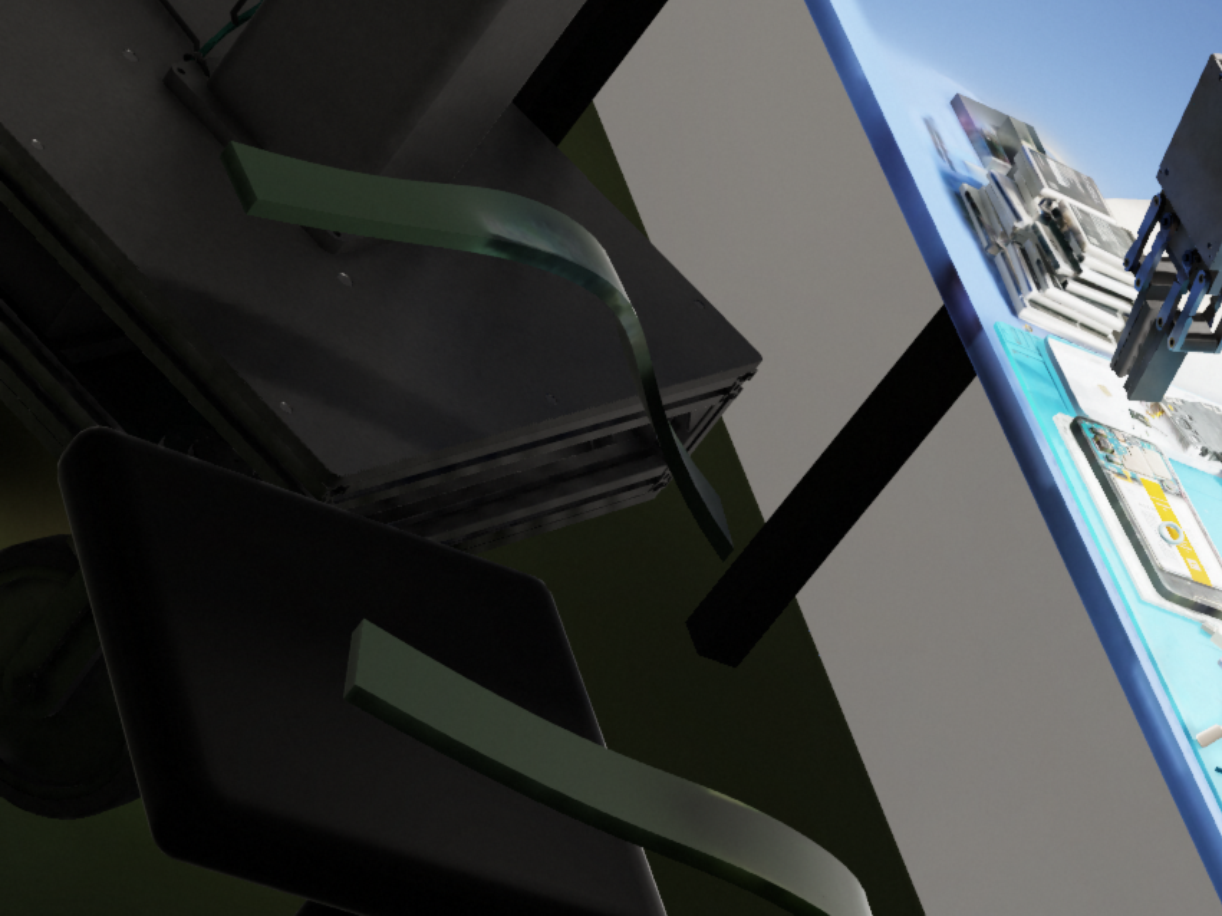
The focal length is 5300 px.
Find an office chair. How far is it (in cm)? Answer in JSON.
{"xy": [355, 750], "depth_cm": 301.5}
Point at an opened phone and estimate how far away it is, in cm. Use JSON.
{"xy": [1196, 585], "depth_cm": 311.0}
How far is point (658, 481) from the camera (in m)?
3.804
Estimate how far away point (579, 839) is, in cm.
308.8
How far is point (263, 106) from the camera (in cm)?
352.5
